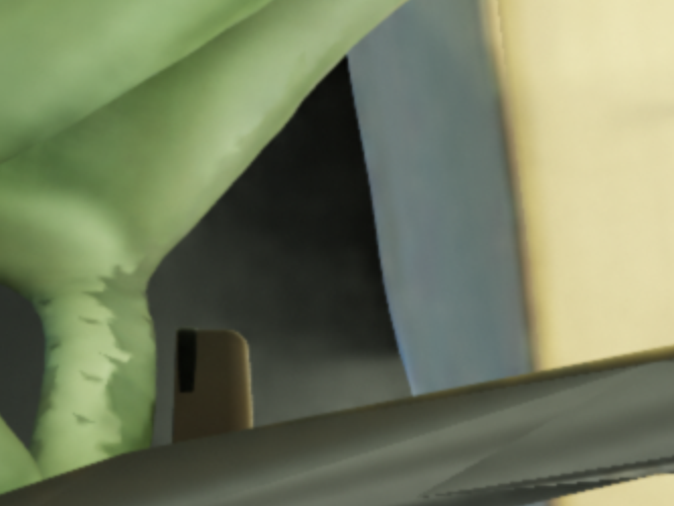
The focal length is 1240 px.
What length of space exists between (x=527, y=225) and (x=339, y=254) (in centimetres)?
27.9

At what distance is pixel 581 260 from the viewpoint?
191mm

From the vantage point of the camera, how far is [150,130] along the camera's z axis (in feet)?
0.33

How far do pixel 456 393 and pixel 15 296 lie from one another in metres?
0.44

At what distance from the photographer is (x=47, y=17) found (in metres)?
0.08

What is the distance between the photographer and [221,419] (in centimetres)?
9.7

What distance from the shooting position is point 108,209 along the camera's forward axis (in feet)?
0.34

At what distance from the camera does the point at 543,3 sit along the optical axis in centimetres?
17.9

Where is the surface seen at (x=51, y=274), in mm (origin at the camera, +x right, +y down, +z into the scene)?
(-24, 2, 104)

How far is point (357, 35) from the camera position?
0.11 m

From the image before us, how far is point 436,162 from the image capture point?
27.6 cm

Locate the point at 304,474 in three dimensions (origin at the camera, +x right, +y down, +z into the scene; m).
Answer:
(-0.001, 0.006, 0.036)

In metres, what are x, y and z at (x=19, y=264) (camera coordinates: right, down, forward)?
(-0.027, 0.001, 0.104)

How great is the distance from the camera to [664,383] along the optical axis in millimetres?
38
